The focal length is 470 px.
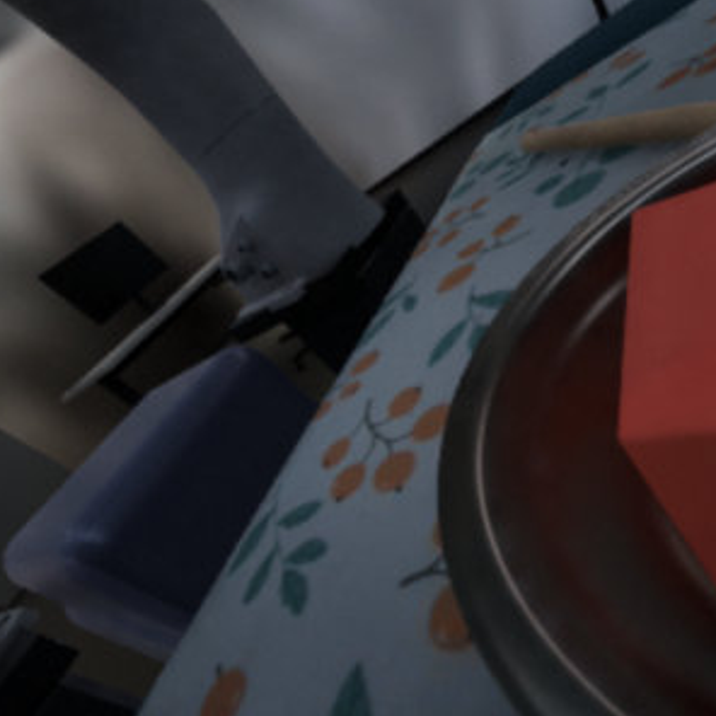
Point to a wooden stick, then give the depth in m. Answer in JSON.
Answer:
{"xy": [680, 124], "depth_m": 0.217}

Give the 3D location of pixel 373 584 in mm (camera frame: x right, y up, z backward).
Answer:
(9, -76, -150)

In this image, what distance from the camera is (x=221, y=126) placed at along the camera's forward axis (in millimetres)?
470

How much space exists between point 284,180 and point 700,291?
465 millimetres

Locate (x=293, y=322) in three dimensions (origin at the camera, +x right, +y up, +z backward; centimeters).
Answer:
(-5.2, 3.0, -57.3)

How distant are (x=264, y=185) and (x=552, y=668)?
485mm

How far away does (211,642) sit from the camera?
191 millimetres

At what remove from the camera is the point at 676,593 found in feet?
0.231

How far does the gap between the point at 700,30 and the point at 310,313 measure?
41.7 cm

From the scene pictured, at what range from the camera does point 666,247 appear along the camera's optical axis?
0.065 metres

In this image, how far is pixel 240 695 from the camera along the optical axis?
0.157 metres

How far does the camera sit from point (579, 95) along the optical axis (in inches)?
16.52

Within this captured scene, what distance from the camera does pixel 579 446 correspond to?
3.61 inches

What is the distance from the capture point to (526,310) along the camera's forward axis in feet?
0.333
